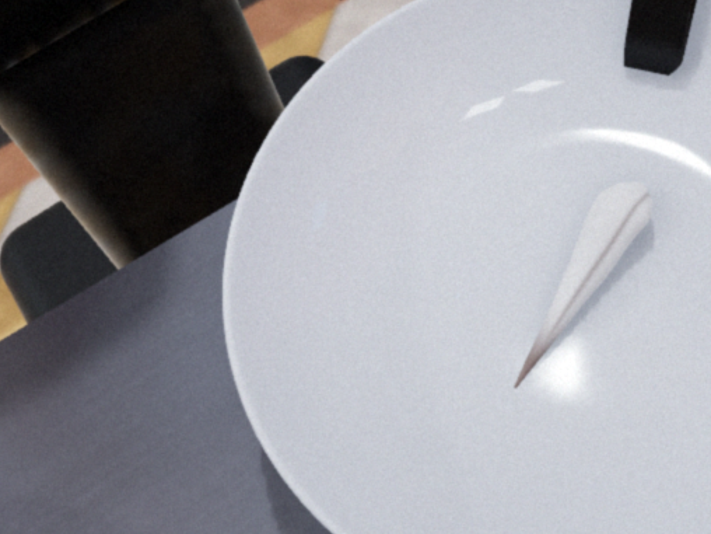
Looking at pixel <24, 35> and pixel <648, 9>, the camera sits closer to pixel <648, 9>.
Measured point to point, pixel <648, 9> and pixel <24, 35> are thirty-six centimetres apart.
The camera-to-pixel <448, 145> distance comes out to fifty-five centimetres.
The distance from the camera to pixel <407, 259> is fifty-three centimetres.
